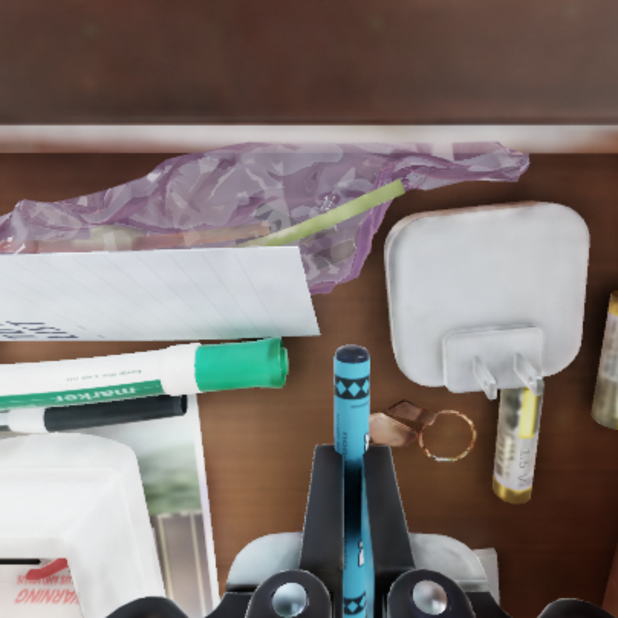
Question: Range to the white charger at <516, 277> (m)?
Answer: Depth: 0.120 m.

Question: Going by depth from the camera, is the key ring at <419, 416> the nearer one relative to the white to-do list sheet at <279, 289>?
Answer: no

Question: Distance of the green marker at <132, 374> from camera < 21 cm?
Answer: yes

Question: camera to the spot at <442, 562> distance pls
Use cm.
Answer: 6.9 cm.

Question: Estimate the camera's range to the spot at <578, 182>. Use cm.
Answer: About 12.8 cm.

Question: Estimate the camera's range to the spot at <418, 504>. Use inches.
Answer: Maybe 6.8 in.

